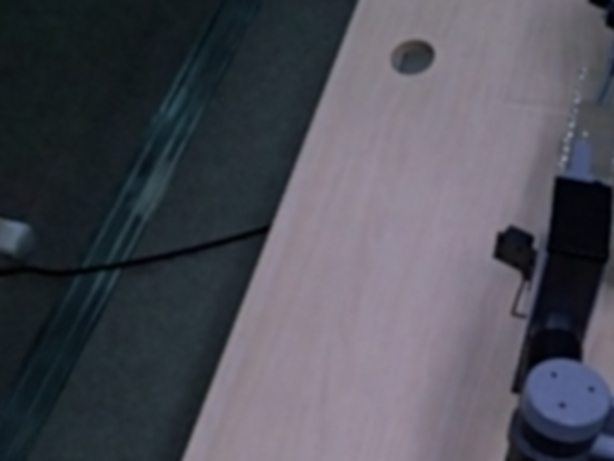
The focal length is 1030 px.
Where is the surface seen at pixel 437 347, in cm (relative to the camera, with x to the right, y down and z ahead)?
(12.1, 10.8, 93.8)

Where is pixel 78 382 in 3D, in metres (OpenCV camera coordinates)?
(-0.378, 0.256, 1.748)

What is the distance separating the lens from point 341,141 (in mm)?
1093

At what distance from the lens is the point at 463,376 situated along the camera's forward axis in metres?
0.916

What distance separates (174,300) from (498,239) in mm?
1064

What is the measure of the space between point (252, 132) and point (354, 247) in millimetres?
957

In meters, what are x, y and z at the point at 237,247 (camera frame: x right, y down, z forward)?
(-0.117, 0.031, 1.815)

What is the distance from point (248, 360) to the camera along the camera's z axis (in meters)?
0.980

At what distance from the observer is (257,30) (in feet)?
6.822

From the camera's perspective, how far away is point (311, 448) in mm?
915

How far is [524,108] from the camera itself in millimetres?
1059

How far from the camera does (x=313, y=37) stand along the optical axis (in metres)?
2.034

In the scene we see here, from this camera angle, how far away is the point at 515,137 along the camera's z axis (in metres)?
1.042

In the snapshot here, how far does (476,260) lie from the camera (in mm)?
977
